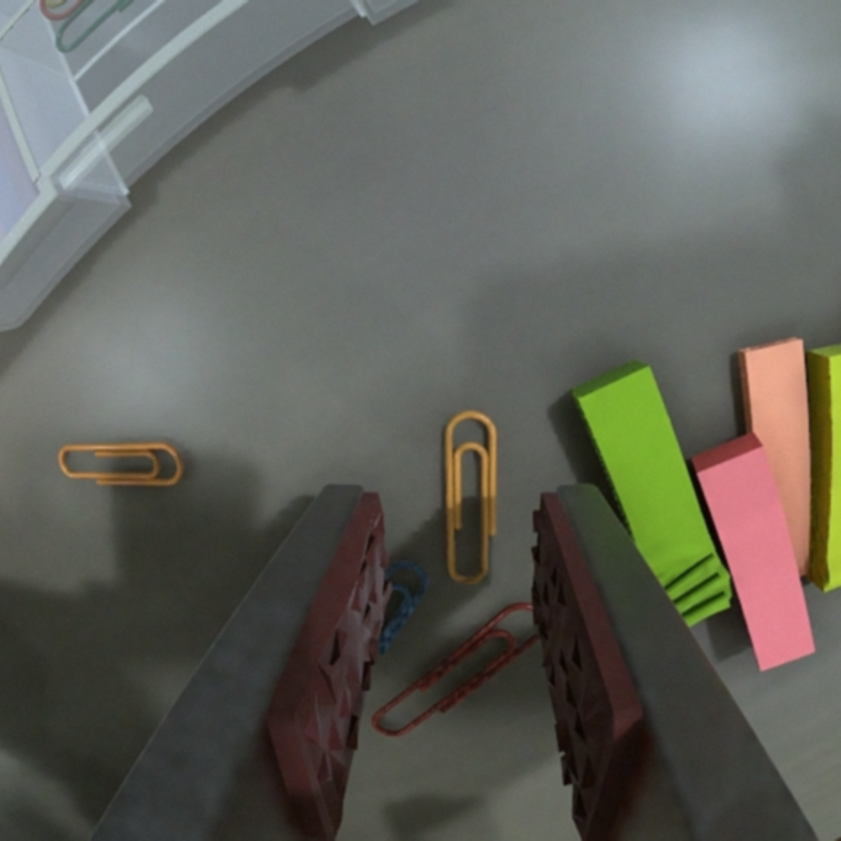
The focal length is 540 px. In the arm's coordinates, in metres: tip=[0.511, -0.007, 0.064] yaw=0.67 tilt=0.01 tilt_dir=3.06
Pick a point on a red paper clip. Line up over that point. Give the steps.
Red paper clip: at (484, 672)
Going straight down, the gripper lands at: (462, 481)
Offset right in the picture ≈ 0.004 m
Offset up in the picture ≈ -0.042 m
Picture right, in the arm's axes = (cos(yaw), sin(yaw)) = (cos(0.67), sin(0.67)) = (0.784, 0.621)
Picture up, in the arm's axes = (-sin(yaw), cos(yaw)) = (-0.621, 0.784)
Move = offset right · picture right + offset up · picture up = 0.004 · (0.784, 0.621) + (-0.042) · (-0.621, 0.784) = (0.029, -0.030) m
New position = tip + move = (0.511, -0.007) + (0.029, -0.030) = (0.540, -0.037) m
Distance to move = √(0.029² + (-0.030)²) = 0.042 m
Lined up before moving (within 0.02 m)? 0.042 ≥ 0.02, so no
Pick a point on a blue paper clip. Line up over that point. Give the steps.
Blue paper clip: at (399, 612)
Going straight down, the gripper lands at: (462, 481)
Offset right in the picture ≈ -0.012 m
Offset up in the picture ≈ -0.026 m
Picture right, in the arm's axes = (cos(yaw), sin(yaw)) = (cos(0.67), sin(0.67)) = (0.784, 0.621)
Picture up, in the arm's axes = (-sin(yaw), cos(yaw)) = (-0.621, 0.784)
Move = offset right · picture right + offset up · picture up = -0.012 · (0.784, 0.621) + (-0.026) · (-0.621, 0.784) = (0.007, -0.028) m
New position = tip + move = (0.511, -0.007) + (0.007, -0.028) = (0.518, -0.035) m
Distance to move = √(0.007² + (-0.028)²) = 0.029 m
Lined up before moving (within 0.02 m)? 0.029 ≥ 0.02, so no
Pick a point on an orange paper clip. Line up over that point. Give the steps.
Orange paper clip: at (139, 447)
Going straight down, the gripper lands at: (462, 481)
Offset right in the picture ≈ -0.062 m
Offset up in the picture ≈ 0.006 m
Picture right, in the arm's axes = (cos(yaw), sin(yaw)) = (cos(0.67), sin(0.67)) = (0.784, 0.621)
Picture up, in the arm's axes = (-sin(yaw), cos(yaw)) = (-0.621, 0.784)
Move = offset right · picture right + offset up · picture up = -0.062 · (0.784, 0.621) + 0.006 · (-0.621, 0.784) = (-0.052, -0.034) m
New position = tip + move = (0.511, -0.007) + (-0.052, -0.034) = (0.459, -0.041) m
Distance to move = √((-0.052)² + (-0.034)²) = 0.062 m
Lined up before moving (within 0.02 m)? 0.062 ≥ 0.02, so no
